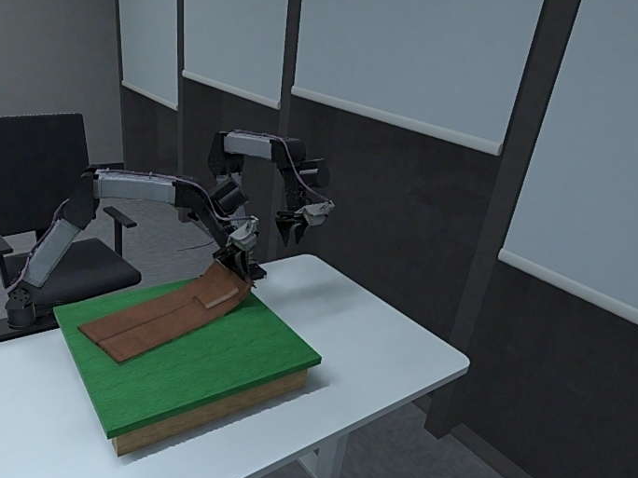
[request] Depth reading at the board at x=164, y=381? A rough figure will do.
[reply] ~1.0 m
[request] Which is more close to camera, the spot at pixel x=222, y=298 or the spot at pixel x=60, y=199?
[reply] the spot at pixel x=222, y=298
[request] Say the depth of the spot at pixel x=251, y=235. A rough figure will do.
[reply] ~1.1 m
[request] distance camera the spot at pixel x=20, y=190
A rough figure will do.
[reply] ~2.0 m
